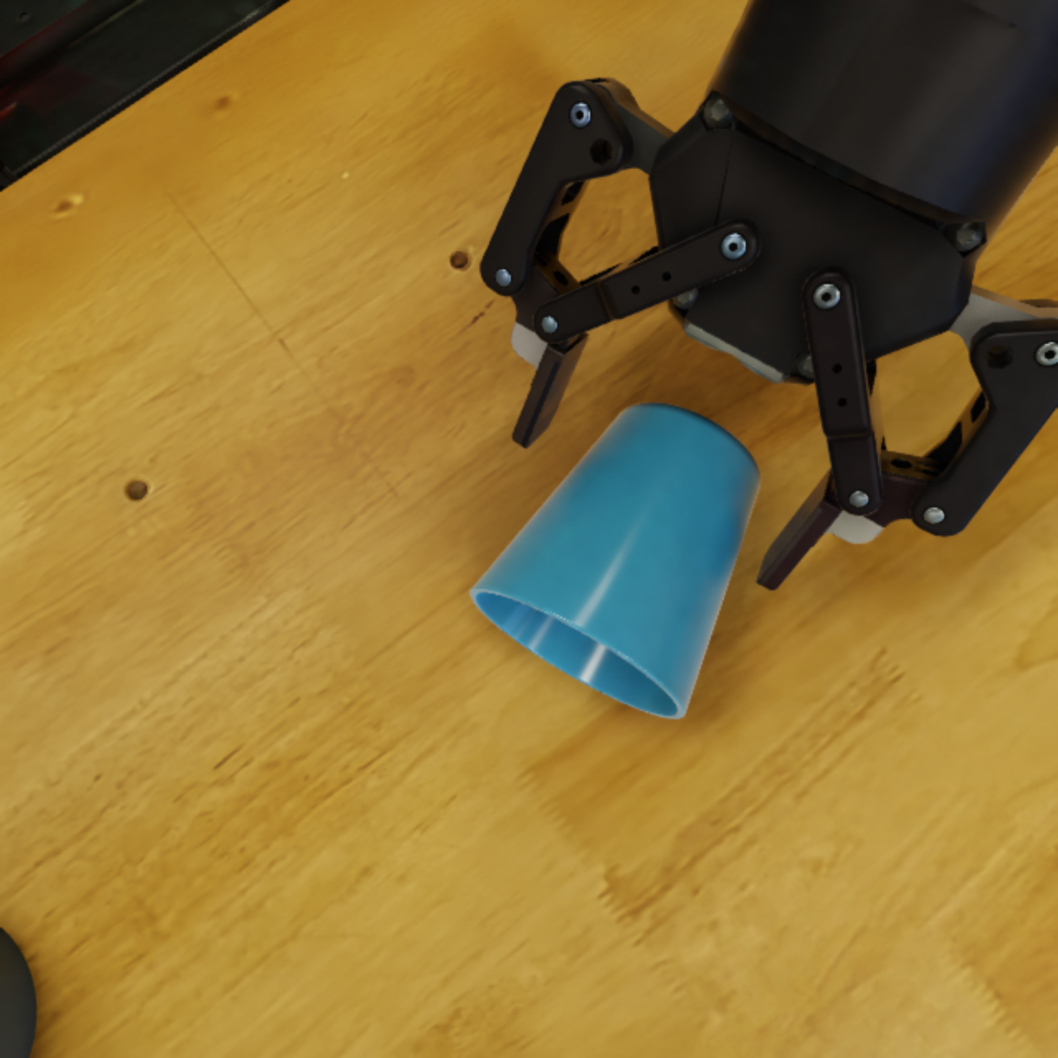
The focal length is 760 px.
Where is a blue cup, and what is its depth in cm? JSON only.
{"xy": [650, 594], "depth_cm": 21.5}
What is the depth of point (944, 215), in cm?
15.7
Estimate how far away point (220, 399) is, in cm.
30.7
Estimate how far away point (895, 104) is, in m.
0.14
